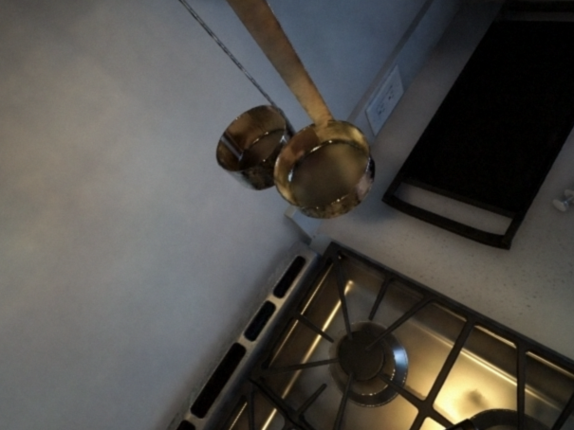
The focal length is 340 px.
Operator: Does the metal ladle near (x=254, y=147) appear deeper in the image than the black tray near (x=511, y=159)? Yes or no?
Robot: no
Operator: Does the spot at (x=333, y=390) appear deeper in the image than the spot at (x=357, y=224)? Yes or no?
Robot: no
Operator: Does the spot at (x=80, y=122) appear deeper in the image than the spot at (x=194, y=65)? Yes or no?
Robot: no
Operator: Does the spot at (x=317, y=106) appear deeper in the image than the spot at (x=300, y=290)? Yes or no?
Robot: no
Operator: What depth does the camera see the spot at (x=473, y=87) at? Roughly is fine.
Robot: approx. 66 cm
Operator: What is the distance between the black tray near (x=511, y=159) and the metal ladle near (x=254, y=147), measured point to point? Roughly is fine.
Robot: approx. 48 cm
